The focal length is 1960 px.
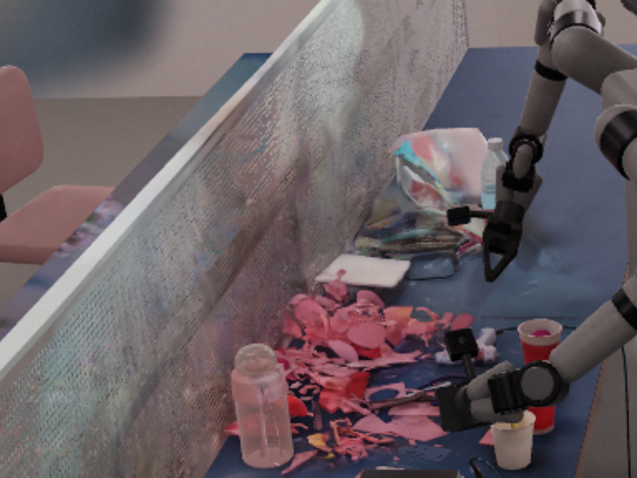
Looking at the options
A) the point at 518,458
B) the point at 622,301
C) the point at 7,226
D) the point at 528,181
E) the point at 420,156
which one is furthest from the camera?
the point at 7,226

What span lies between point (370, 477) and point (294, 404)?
0.839 feet

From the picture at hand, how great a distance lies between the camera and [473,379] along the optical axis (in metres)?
2.808

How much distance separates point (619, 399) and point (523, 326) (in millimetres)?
1591

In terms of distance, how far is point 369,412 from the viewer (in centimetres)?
330.4

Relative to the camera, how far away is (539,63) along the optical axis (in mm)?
3476

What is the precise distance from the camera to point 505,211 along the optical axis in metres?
3.568

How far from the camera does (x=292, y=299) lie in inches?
142.37

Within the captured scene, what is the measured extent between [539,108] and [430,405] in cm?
58.8

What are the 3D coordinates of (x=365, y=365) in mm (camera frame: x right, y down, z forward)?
(83, 223, 3443)

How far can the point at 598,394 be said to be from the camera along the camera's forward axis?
332.8cm

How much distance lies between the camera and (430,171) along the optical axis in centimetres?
416.9

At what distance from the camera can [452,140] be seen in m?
4.265

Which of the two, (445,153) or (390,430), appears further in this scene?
(445,153)

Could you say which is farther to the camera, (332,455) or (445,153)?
(445,153)

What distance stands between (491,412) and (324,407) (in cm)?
64.7

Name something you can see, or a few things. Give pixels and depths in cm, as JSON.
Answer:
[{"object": "pink disc", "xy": [364, 332], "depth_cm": 350.8}, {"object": "pink water bottle", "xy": [252, 422], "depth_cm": 313.3}]

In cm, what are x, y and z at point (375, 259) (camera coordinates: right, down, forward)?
(11.5, 4.2, 393.6)
